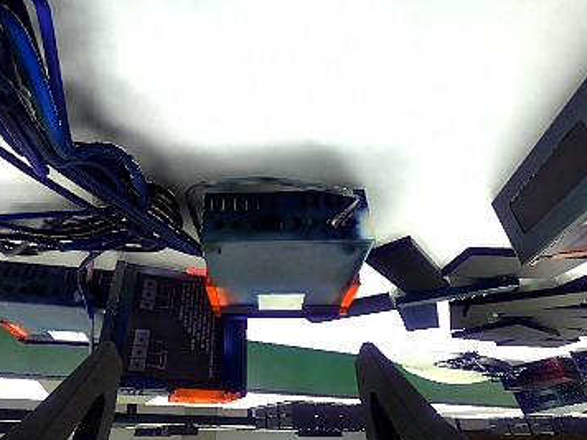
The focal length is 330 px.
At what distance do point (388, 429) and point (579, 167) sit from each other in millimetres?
105

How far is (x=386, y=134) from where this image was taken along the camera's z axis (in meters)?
0.133

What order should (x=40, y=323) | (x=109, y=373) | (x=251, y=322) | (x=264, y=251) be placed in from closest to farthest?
1. (x=109, y=373)
2. (x=264, y=251)
3. (x=40, y=323)
4. (x=251, y=322)

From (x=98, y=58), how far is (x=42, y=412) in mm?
98

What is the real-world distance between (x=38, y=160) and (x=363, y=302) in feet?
0.742

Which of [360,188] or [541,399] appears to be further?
[541,399]

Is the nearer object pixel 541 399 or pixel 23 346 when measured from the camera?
pixel 23 346

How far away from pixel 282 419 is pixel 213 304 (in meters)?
0.890

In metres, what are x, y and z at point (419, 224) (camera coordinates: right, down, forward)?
(0.061, 0.006, 0.184)

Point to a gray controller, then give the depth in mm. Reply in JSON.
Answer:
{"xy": [317, 254], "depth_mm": 145}

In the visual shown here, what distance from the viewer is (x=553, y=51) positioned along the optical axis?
11.5 centimetres

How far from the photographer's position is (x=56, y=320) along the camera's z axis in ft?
0.627

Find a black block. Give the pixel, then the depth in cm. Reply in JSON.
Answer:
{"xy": [533, 330], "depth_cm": 31.3}

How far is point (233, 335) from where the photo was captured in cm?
19.1

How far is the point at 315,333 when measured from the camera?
340 mm

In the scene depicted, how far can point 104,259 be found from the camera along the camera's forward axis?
0.616ft

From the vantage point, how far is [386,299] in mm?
254

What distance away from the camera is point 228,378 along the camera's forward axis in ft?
0.575

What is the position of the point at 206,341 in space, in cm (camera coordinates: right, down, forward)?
(-5.4, 7.5, 18.1)
